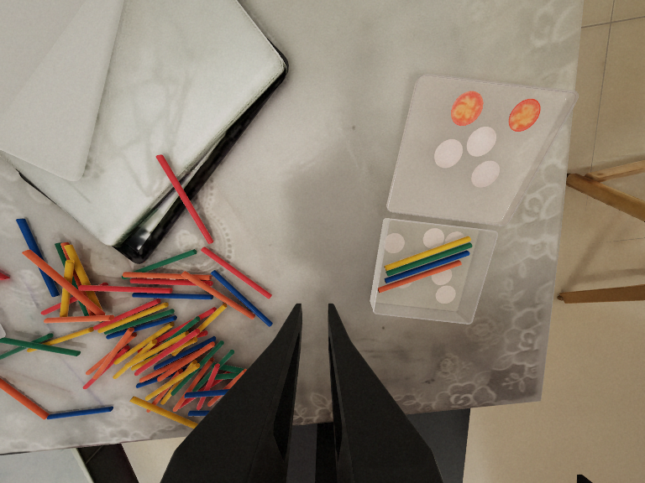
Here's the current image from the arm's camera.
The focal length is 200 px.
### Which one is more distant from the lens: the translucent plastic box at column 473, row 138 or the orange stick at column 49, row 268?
The orange stick is the more distant one.

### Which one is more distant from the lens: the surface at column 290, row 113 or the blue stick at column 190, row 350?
The blue stick at column 190, row 350 is the more distant one.

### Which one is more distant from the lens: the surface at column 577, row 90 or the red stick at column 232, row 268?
The surface at column 577, row 90 is the more distant one.

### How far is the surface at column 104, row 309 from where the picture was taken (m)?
Maybe 0.194 m.

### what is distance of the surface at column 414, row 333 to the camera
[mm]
About 194 mm.

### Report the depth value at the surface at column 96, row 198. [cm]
About 15.9 cm from the camera.

